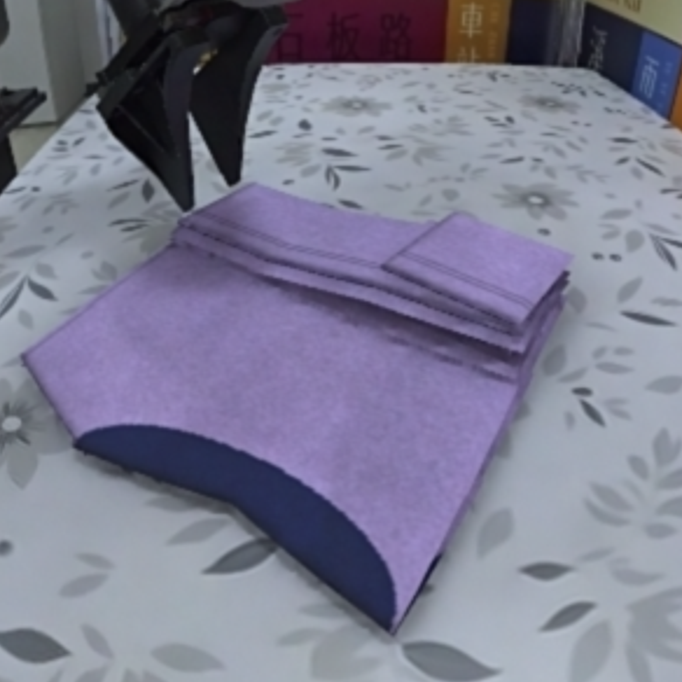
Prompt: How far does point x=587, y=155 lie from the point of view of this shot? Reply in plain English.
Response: The depth of point x=587, y=155 is 50.7 centimeters.

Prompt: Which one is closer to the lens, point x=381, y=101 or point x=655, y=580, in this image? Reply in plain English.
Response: Between point x=381, y=101 and point x=655, y=580, the one closer to the camera is point x=655, y=580.

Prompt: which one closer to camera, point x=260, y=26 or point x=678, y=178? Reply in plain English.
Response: Depth-wise, of point x=260, y=26 and point x=678, y=178, the nearer is point x=260, y=26.

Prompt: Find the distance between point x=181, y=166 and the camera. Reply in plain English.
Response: Point x=181, y=166 is at a depth of 33.8 centimeters.

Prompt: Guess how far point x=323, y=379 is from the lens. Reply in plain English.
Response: In camera coordinates, point x=323, y=379 has a depth of 29.1 centimeters.

